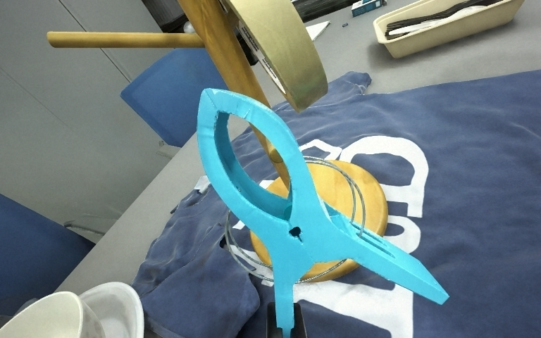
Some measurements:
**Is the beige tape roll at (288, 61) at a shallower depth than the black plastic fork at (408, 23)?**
Yes

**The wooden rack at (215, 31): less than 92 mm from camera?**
No

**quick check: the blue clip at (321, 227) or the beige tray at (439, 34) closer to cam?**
The blue clip

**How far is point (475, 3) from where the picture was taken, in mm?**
433 mm

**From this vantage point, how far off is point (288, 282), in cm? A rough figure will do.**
10 cm

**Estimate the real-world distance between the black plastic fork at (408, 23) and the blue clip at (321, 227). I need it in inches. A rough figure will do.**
23 in

